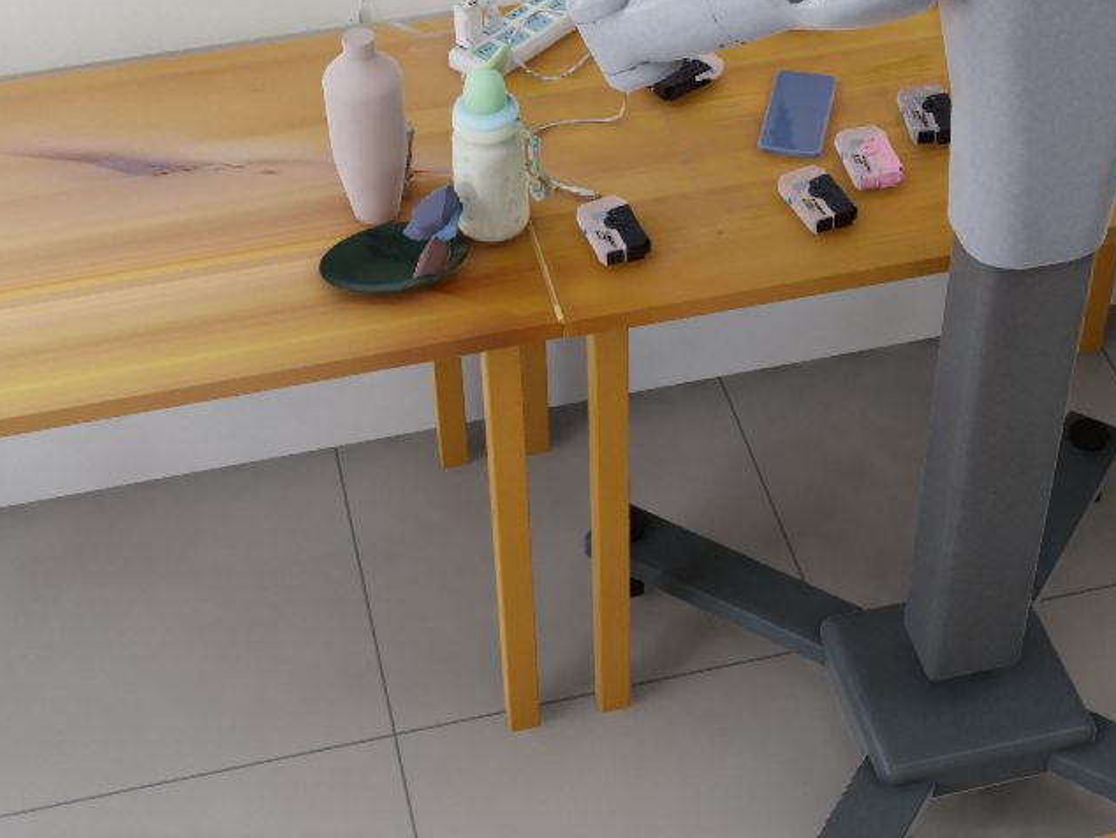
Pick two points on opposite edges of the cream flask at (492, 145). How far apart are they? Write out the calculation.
True size ≈ 9.6 cm
Edges: (452, 158), (533, 133)
Size in the image = sqrt((533 - 452)^2 + (158 - 133)^2) = 85 px
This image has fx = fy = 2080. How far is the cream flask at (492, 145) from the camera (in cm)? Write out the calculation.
Distance from the camera = focal length * true size / size in the image = 2080 * 9.6 / 85 = 234.9 cm
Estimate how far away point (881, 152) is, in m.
2.396
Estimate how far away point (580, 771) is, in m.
2.685
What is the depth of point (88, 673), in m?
2.810
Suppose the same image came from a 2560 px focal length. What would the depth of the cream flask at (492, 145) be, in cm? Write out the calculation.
Distance from the camera = focal length * true size / size in the image = 2560 * 9.6 / 85 = 289.1 cm
